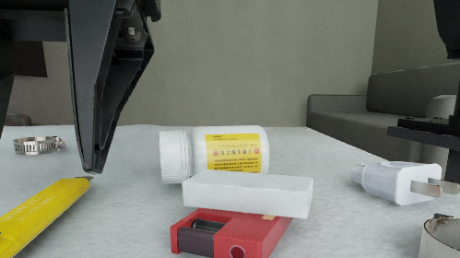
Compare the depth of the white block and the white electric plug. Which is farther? the white electric plug
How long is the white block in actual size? 5.1 cm
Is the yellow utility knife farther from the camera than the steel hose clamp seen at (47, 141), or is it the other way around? the steel hose clamp
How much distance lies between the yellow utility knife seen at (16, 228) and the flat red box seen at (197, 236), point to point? 6.2 cm
